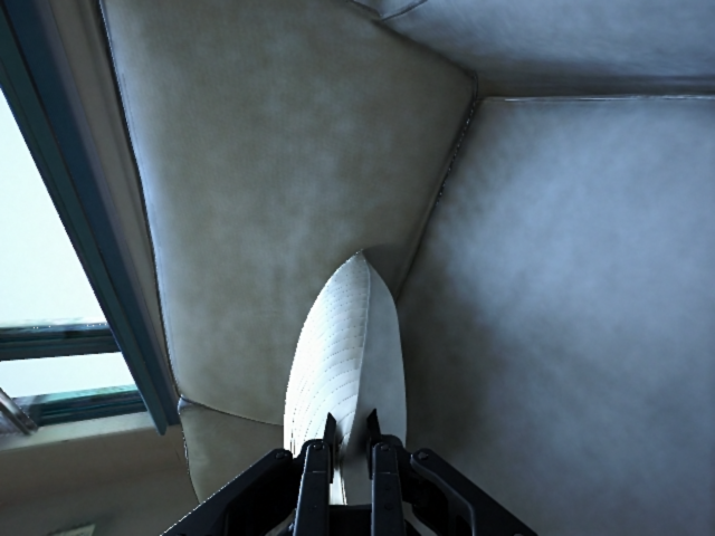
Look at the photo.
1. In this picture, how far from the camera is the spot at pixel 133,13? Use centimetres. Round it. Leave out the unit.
28
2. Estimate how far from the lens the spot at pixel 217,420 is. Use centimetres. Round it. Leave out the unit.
77
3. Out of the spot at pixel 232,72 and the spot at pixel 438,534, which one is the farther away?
spot at pixel 232,72
